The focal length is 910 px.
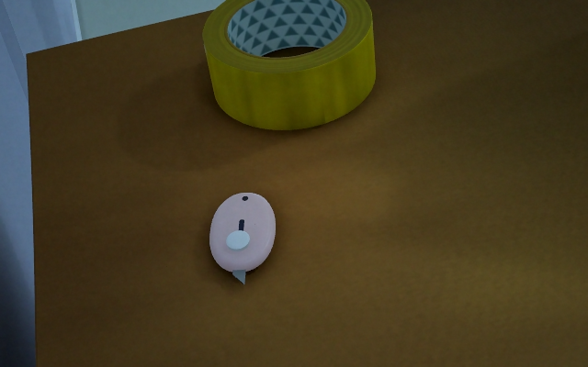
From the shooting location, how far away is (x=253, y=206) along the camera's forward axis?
505mm

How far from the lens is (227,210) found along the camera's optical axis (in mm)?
505

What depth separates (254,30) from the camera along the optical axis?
61.4 centimetres

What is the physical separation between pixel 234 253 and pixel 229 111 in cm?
13.0

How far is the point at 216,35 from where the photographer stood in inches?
22.62

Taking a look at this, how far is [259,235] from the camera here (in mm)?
488

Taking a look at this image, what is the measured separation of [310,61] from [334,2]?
69mm

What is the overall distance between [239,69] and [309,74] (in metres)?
0.042

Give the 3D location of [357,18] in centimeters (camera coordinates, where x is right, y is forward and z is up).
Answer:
(4.0, 57.0, 10.3)

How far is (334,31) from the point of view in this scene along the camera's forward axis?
1.996ft

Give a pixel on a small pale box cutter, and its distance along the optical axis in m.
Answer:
(246, 230), 0.492 m

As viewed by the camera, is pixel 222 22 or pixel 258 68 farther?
pixel 222 22

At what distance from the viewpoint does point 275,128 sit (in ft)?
1.858

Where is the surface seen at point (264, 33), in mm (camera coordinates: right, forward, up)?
(-20, 620, 102)

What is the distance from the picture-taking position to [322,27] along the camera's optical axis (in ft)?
2.019

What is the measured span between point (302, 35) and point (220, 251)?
0.669 ft

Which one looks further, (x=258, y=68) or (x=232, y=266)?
(x=258, y=68)

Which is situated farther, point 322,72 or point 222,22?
point 222,22
